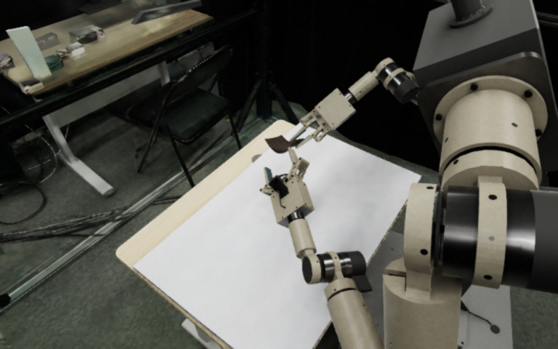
| farther of the folding chair at pixel (175, 110) and the dark brown comb at pixel (277, 143) | the folding chair |
| lens-to-surface at (36, 169) distance | 2.12 meters |
| dist the surface at (275, 165) to the dark brown comb at pixel (277, 143) | 0.29 meters |
